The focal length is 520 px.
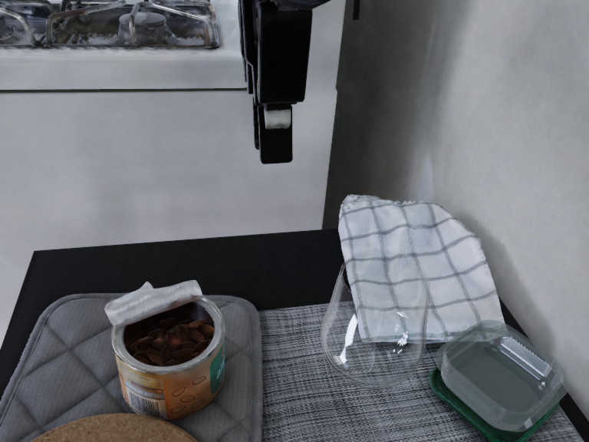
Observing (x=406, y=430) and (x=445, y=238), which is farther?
(x=445, y=238)

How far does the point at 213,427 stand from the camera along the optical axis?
0.40 metres

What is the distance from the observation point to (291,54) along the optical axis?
282mm

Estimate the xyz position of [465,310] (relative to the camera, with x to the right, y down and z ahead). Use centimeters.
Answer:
(16.8, 8.8, 50.9)

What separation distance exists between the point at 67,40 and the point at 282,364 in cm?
56.3

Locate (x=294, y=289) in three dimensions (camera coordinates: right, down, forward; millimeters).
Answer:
(0, 74, 555)

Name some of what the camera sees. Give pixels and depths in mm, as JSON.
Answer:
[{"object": "clear glass", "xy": [368, 316], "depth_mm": 390}, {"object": "clear container", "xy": [518, 372], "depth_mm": 467}, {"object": "opened can", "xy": [205, 381], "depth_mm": 399}, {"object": "grate", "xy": [21, 18], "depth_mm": 633}]

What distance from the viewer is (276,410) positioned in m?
0.43

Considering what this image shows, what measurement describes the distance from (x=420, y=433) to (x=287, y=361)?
0.13 m

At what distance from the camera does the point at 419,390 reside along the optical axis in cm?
45.6

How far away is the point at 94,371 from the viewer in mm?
441

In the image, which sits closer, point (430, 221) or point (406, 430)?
point (406, 430)

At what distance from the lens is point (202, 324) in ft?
1.45

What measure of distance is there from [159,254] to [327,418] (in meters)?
0.27

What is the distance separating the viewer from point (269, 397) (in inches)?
17.43

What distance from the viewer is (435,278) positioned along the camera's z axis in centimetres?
55.4

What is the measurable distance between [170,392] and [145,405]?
0.094 ft

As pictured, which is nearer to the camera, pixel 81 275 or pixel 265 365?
pixel 265 365
